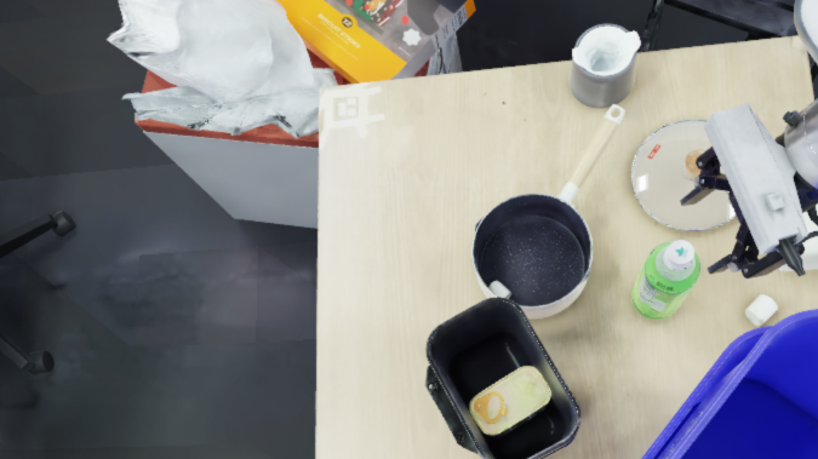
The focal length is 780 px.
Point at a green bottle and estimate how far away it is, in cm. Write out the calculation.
Position in the image: (648, 296)
Edges: (641, 269), (688, 293)
Size in pixels = √((688 - 641)² + (293 - 269)²) = 53 px
True size ≈ 6.4 cm
Depth = focal length × true size / size in pixels = 780 × 6.4 / 53 = 94.2 cm
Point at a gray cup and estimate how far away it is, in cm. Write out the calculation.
Position in the image: (605, 97)
Edges: (569, 85), (634, 78)
Size in pixels = √((634 - 569)² + (85 - 78)²) = 65 px
True size ≈ 9.4 cm
Depth = focal length × true size / size in pixels = 780 × 9.4 / 65 = 112.8 cm
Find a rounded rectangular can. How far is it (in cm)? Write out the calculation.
Position in the image: (521, 394)
Edges: (477, 423), (545, 380)
Size in pixels = √((545 - 477)² + (423 - 380)²) = 80 px
True size ≈ 10.1 cm
Depth = focal length × true size / size in pixels = 780 × 10.1 / 80 = 98.5 cm
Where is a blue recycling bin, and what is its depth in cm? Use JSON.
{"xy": [771, 455], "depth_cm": 90.4}
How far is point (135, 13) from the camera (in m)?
1.232
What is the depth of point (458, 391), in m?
1.060
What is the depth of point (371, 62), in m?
1.423
